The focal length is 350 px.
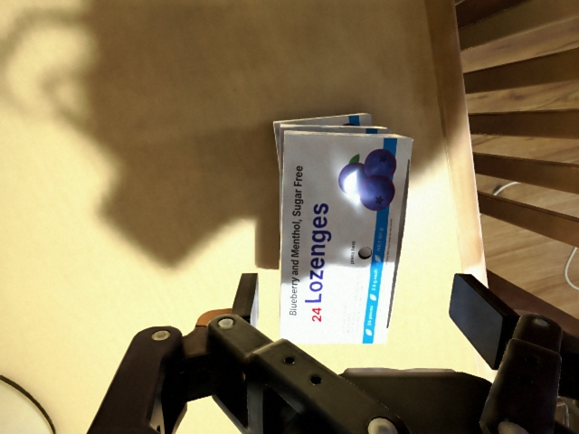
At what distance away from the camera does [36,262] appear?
286 millimetres

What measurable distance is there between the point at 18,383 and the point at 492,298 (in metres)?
0.393

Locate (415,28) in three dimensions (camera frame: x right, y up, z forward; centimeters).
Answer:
(8.7, 13.0, 24.2)

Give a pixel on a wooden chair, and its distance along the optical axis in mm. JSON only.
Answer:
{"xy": [497, 75], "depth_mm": 343}

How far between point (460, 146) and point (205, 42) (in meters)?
0.200

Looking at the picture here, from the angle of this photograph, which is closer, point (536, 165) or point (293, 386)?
point (293, 386)

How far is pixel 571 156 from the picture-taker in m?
1.058

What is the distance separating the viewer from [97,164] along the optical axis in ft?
0.868

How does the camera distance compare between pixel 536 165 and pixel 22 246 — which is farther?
pixel 536 165

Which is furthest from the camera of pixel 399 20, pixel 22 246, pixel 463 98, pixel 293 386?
pixel 22 246

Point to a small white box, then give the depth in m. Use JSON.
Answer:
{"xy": [335, 268], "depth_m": 0.193}

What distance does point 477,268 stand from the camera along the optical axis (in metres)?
0.298

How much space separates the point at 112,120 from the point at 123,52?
0.155 ft

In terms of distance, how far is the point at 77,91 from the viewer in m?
0.250

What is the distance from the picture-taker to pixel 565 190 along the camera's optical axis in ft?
0.989

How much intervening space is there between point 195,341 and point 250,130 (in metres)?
0.182

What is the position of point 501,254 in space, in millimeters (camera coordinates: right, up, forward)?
(690, -122, 1146)

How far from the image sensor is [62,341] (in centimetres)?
30.8

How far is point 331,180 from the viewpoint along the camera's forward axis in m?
0.179
